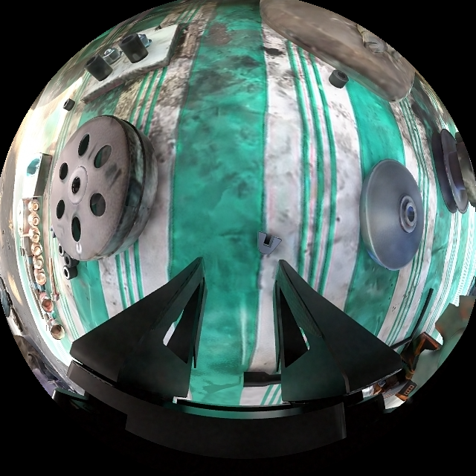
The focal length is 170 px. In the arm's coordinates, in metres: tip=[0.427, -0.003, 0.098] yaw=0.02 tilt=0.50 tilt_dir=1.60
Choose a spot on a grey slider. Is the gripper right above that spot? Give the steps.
Grey slider: pixel (274, 242)
Going straight down, the gripper lands at: (240, 254)
Offset right in the image ≈ 0.023 m
Offset up in the image ≈ 0.013 m
Image right, in the arm's axes = (cos(yaw), sin(yaw)) = (cos(0.02), sin(0.02)) = (1.000, 0.020)
Image up, in the arm's axes = (-sin(yaw), cos(yaw)) = (-0.020, 1.000)
Move = offset right × image right + offset up × image up = 0.023 × (1.000, 0.020) + 0.013 × (-0.020, 1.000) = (0.023, 0.013) m
New position = tip + move = (0.427, -0.003) + (0.023, 0.013) = (0.450, 0.010) m
Length of the move = √(0.023² + 0.013²) = 0.026 m
Lined up (within 0.02 m)? 0.026 ≥ 0.02, so no
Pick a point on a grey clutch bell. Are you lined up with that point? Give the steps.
Grey clutch bell: pixel (126, 198)
Going straight down, the gripper lands at: (240, 254)
Offset right in the image ≈ -0.077 m
Offset up in the image ≈ 0.043 m
Image right, in the arm's axes = (cos(yaw), sin(yaw)) = (cos(0.02), sin(0.02)) = (1.000, 0.020)
Image up, in the arm's axes = (-sin(yaw), cos(yaw)) = (-0.020, 1.000)
Move = offset right × image right + offset up × image up = -0.077 × (1.000, 0.020) + 0.043 × (-0.020, 1.000) = (-0.078, 0.041) m
New position = tip + move = (0.427, -0.003) + (-0.078, 0.041) = (0.349, 0.038) m
Length of the move = √((-0.078)² + 0.041²) = 0.088 m
Lined up (within 0.02 m)? 0.088 ≥ 0.02, so no
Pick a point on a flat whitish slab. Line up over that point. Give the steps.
Flat whitish slab: pixel (146, 69)
Going straight down, the gripper lands at: (240, 254)
Offset right in the image ≈ -0.113 m
Offset up in the image ≈ 0.205 m
Image right, in the arm's axes = (cos(yaw), sin(yaw)) = (cos(0.02), sin(0.02)) = (1.000, 0.020)
Image up, in the arm's axes = (-sin(yaw), cos(yaw)) = (-0.020, 1.000)
Move = offset right × image right + offset up × image up = -0.113 × (1.000, 0.020) + 0.205 × (-0.020, 1.000) = (-0.117, 0.203) m
New position = tip + move = (0.427, -0.003) + (-0.117, 0.203) = (0.310, 0.200) m
Length of the move = √((-0.117)² + 0.203²) = 0.234 m
Lined up to begin with (within 0.02 m)? 0.234 ≥ 0.02, so no
